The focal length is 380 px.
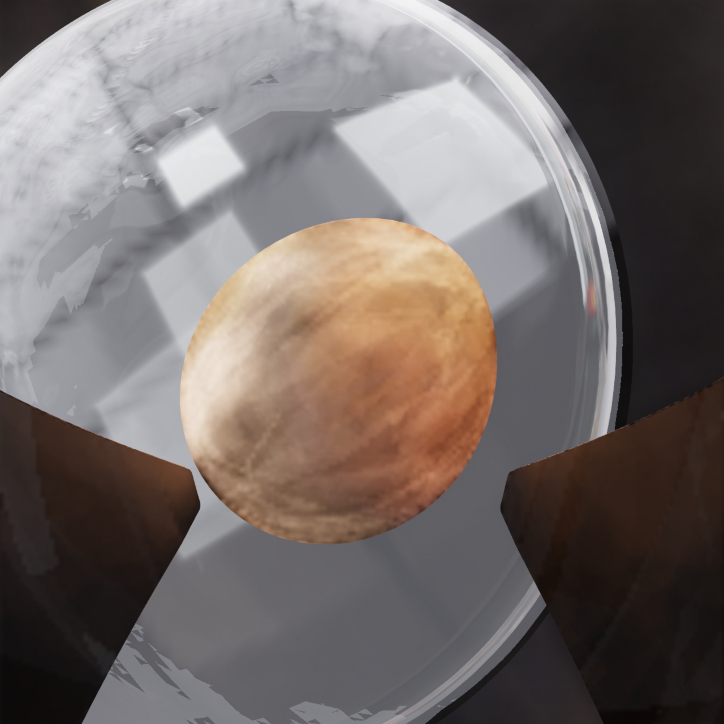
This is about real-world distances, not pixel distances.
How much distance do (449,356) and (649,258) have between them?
0.074m

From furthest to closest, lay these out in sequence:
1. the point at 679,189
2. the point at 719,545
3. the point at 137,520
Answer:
the point at 679,189 → the point at 137,520 → the point at 719,545

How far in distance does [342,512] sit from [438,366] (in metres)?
0.037

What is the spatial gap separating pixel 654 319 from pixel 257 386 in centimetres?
10.8

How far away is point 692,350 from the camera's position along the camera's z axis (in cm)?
7.4

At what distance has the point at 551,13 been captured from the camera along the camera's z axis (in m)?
0.087

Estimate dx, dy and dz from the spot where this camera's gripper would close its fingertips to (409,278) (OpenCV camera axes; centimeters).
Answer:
(1.4, -4.9, 0.0)

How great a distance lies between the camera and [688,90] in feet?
0.207

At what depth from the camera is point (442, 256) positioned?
0.085 m

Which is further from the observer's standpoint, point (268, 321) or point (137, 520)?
point (268, 321)

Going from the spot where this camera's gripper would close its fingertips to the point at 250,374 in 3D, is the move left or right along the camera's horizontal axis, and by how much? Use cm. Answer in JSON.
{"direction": "left", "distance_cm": 2.1}

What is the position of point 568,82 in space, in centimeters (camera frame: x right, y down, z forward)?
(7.6, -10.3, 9.6)

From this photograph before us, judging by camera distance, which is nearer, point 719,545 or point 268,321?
point 719,545

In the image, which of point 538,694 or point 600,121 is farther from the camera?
point 600,121

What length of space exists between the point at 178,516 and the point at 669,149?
6.67 inches

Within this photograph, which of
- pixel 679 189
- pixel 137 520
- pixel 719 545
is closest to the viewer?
pixel 719 545

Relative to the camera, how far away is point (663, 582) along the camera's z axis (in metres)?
0.029

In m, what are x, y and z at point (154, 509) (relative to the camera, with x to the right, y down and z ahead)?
(-0.040, 0.029, 0.061)

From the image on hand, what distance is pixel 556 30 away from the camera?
9.0 centimetres

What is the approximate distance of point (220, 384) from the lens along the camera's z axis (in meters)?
0.079

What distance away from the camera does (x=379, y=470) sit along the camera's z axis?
0.248 feet

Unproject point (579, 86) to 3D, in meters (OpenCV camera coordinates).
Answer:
(0.079, -0.100, 0.094)

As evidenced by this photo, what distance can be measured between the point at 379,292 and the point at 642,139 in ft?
0.343

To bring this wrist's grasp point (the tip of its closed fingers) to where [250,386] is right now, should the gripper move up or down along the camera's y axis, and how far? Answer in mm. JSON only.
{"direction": "up", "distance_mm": 25}

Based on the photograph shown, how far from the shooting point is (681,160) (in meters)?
0.073

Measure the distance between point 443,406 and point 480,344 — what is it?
0.017m

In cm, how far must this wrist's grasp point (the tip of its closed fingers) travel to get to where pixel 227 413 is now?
3.3
